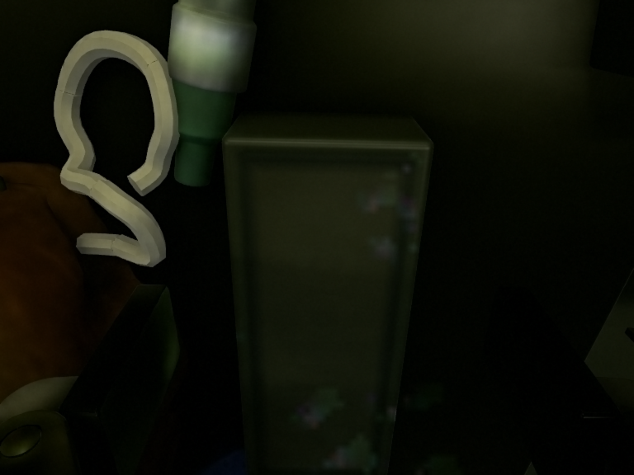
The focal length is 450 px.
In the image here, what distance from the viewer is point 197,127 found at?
11.5 cm

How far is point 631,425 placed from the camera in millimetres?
65

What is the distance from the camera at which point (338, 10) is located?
121 millimetres

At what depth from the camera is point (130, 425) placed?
82mm

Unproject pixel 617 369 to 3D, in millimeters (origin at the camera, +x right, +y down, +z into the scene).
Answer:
(753, 330, 1140)

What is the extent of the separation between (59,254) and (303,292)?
6.9 centimetres

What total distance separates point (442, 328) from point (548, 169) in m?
0.07

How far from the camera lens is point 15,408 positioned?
0.07m

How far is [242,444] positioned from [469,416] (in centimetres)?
9.5

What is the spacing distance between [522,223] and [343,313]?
6.9cm

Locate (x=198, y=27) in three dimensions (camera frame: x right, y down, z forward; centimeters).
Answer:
(-2.7, -4.8, 10.5)

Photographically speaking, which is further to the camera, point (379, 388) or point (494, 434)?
point (494, 434)

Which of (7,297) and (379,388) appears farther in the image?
(379,388)

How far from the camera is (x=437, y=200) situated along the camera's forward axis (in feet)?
0.48

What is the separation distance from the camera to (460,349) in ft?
0.57

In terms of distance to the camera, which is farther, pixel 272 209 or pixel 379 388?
pixel 379 388

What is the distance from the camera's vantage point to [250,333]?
0.13 meters
